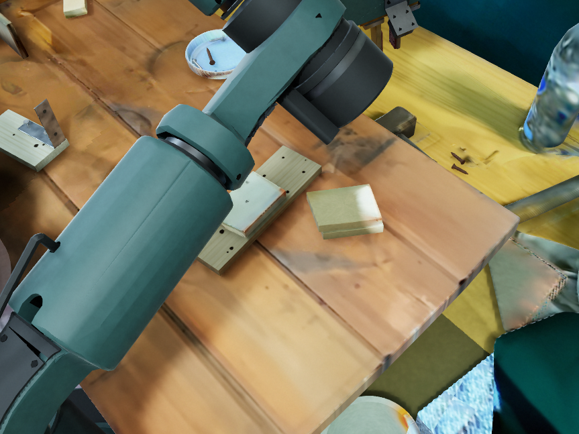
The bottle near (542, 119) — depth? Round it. Estimated at 87 cm.
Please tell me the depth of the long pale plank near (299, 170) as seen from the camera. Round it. 72 cm, roughly.
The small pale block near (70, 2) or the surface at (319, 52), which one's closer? The surface at (319, 52), by the look of it.
